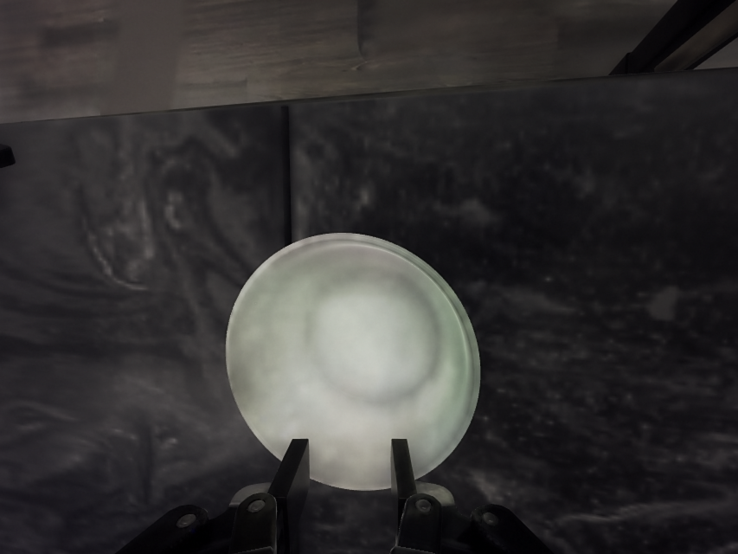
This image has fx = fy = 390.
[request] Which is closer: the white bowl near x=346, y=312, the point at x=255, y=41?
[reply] The white bowl near x=346, y=312
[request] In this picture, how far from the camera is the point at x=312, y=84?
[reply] 1.288 m
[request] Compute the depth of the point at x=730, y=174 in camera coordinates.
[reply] 0.167 m
